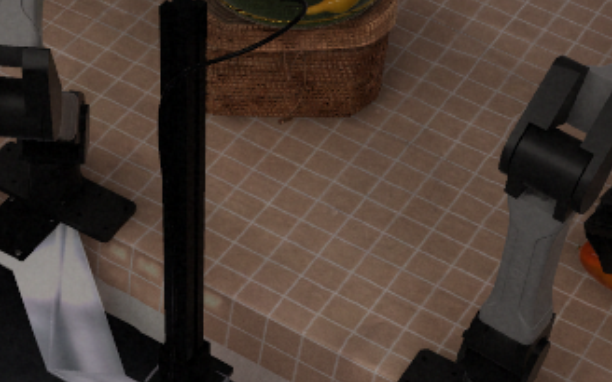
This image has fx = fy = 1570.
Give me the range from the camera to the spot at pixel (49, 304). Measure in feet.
approx. 6.0 ft

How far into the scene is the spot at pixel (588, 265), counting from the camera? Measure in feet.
approx. 6.1 ft

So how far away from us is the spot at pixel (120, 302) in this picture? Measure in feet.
approx. 6.4 ft

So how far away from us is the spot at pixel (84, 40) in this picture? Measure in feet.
approx. 7.0 ft

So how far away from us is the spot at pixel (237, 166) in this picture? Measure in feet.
approx. 6.5 ft

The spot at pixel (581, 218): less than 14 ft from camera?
yes

